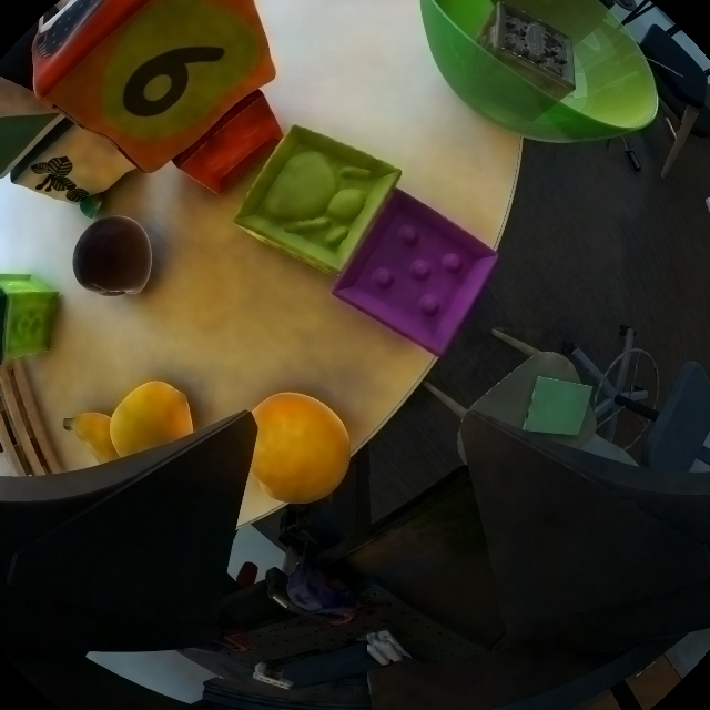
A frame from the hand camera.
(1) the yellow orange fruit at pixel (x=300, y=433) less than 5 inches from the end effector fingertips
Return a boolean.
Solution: true
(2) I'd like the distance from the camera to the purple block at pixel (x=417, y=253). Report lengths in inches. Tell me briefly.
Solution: Roughly 5.1 inches from the viewpoint.
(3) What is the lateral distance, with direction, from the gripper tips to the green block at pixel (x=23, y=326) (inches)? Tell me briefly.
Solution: From here, 10.3 inches left.
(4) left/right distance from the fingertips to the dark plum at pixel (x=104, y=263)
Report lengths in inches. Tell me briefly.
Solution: For the dark plum at pixel (x=104, y=263): 5.4 inches left.
